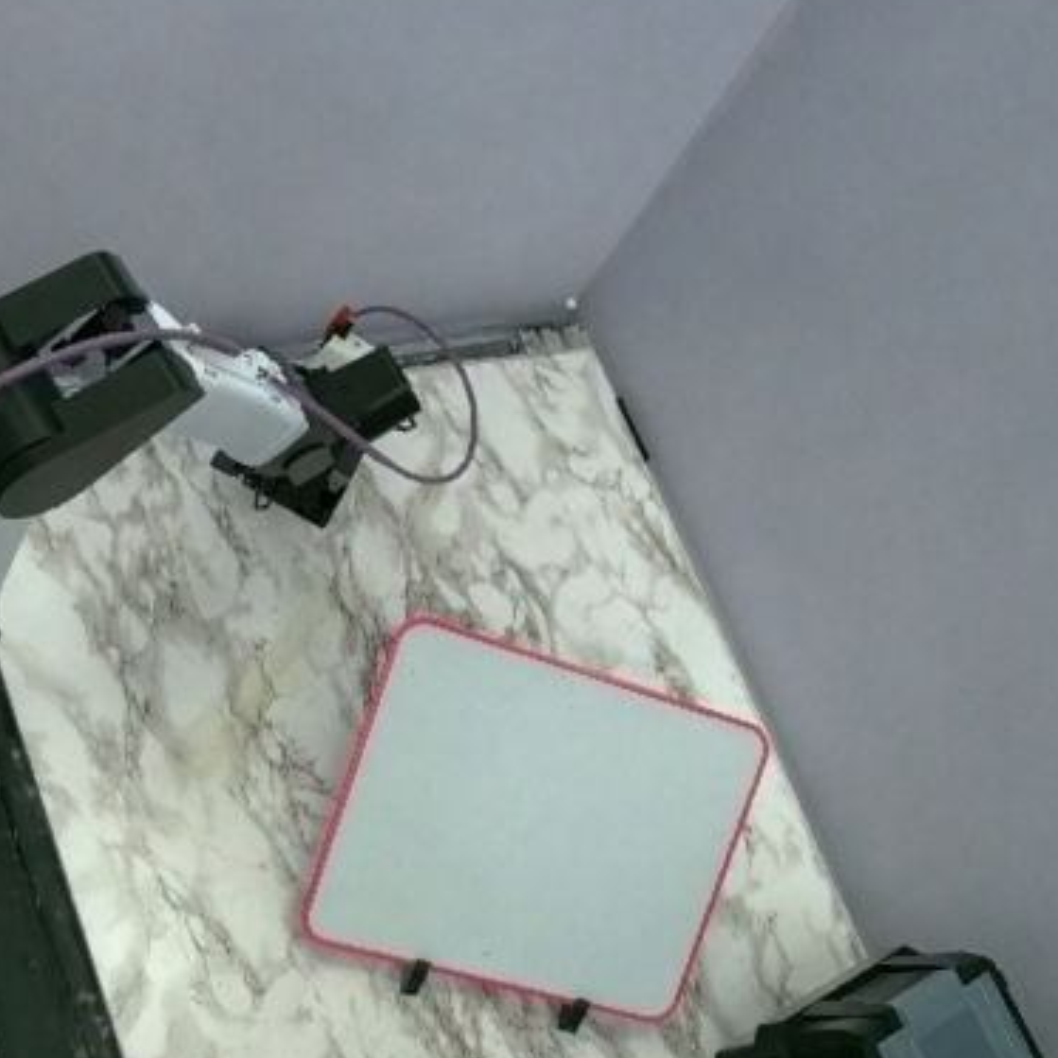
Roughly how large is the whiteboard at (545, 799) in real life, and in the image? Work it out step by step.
Actual size ≈ 28.0 cm
Endpoints: (485, 983), (589, 669)
Size in the image = √((589 - 485)² + (983 - 669)²) = 331 px
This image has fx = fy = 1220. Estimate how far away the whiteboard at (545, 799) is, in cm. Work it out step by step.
Depth = focal length × actual size / size in the image = 1220 × 28.0 / 331 = 103.2 cm
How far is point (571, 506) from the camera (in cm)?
128.2
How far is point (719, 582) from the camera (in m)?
1.304
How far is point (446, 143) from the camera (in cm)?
105.5
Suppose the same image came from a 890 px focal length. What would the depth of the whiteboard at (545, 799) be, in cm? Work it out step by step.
Depth = focal length × actual size / size in the image = 890 × 28.0 / 331 = 75.3 cm
